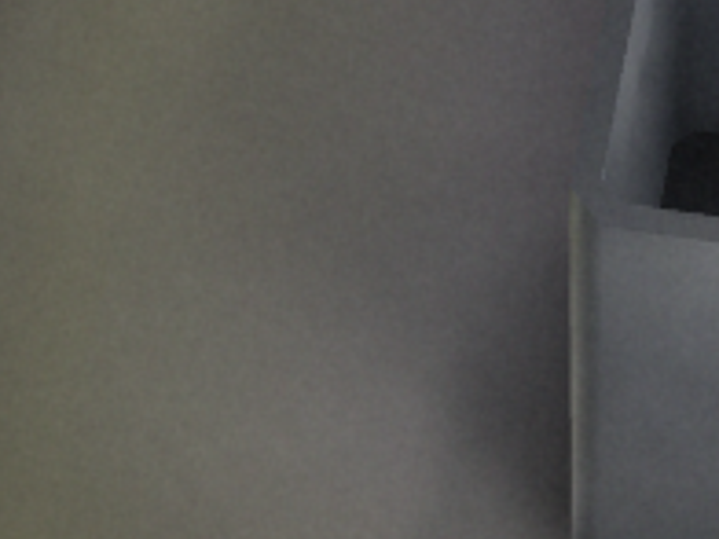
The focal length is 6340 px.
Q1. Find the distance between the point at (489,298) and the camera.
1) 89 centimeters
2) 21 centimeters
3) 184 centimeters
4) 43 centimeters
A1. 4

Q2. How long would a straight line from the point at (621,350) to the point at (335,181) be?
1) 5 centimeters
2) 2 centimeters
A2. 1

Q3. the camera and the point at (544,412) more than 20 centimeters apart?
1) No
2) Yes
A3. 2

